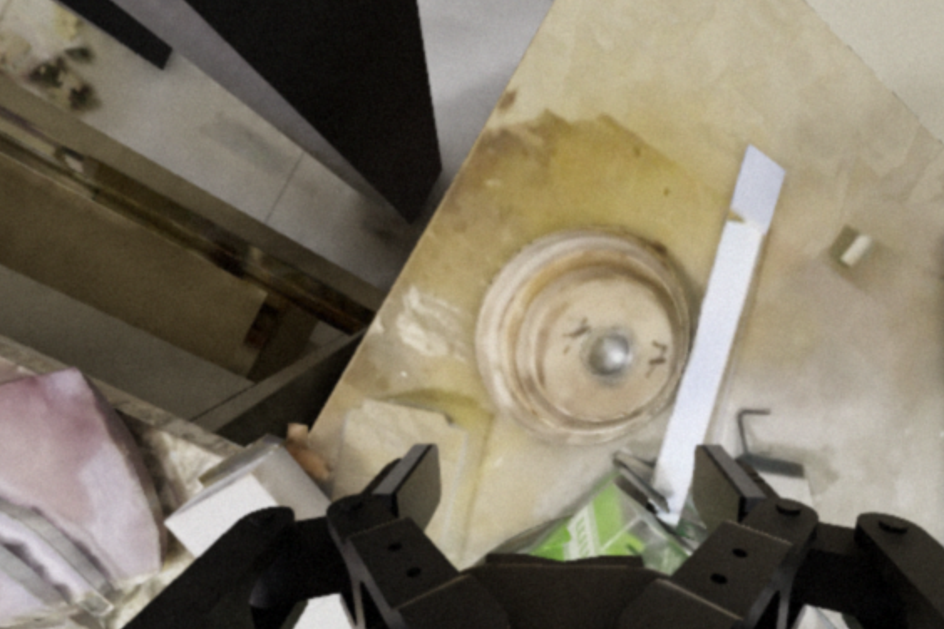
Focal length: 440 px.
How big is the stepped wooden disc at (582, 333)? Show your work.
True span ≈ 9.5 cm
Edges: (582, 227), (582, 444)
Span in the image = 444 - 227 = 217 px
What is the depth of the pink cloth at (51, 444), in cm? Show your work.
True span ≈ 7.3 cm
Edges: (20, 505), (87, 378)
Span in the image = √((87 - 20)² + (505 - 378)²) = 144 px
Distance = focal length × true span / span in the image = 440 × 7.3 / 144 = 22.3 cm
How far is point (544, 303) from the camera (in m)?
0.167
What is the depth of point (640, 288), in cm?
16.9
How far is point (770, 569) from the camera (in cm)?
7.2
